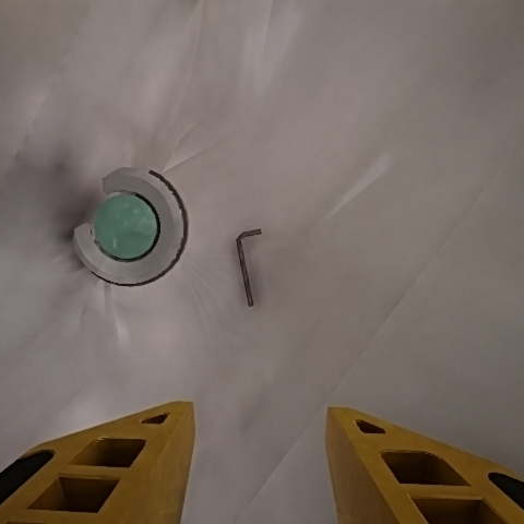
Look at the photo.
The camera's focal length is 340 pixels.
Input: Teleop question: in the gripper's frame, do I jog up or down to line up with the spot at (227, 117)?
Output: To aim directly at the spot at (227, 117), the end effector must shift, in its own frame, up.
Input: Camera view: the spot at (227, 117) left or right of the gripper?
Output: Horizontally, the spot at (227, 117) is offset from the gripper to the left.
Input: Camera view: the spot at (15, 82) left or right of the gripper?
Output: Horizontally, the spot at (15, 82) is offset from the gripper to the left.
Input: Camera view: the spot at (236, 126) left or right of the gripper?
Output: Horizontally, the spot at (236, 126) is offset from the gripper to the left.
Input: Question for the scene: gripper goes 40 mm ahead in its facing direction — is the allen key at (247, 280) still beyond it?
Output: yes
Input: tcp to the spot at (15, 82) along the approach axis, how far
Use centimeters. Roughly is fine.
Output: Depth-wise, along the approach, the spot at (15, 82) lies in front of the fingers by 8 cm.
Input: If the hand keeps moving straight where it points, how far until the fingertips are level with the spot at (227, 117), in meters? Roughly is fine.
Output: The fingertips would draw even with the spot at (227, 117) after a forward move of 0.11 m.
